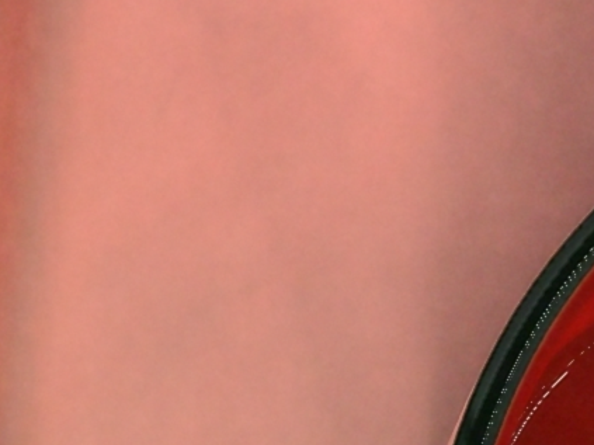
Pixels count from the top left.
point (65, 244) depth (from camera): 8 inches
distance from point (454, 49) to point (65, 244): 2 inches
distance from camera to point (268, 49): 8 inches
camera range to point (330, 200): 8 inches
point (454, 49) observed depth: 8 inches
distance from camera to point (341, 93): 8 inches
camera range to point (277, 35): 8 inches
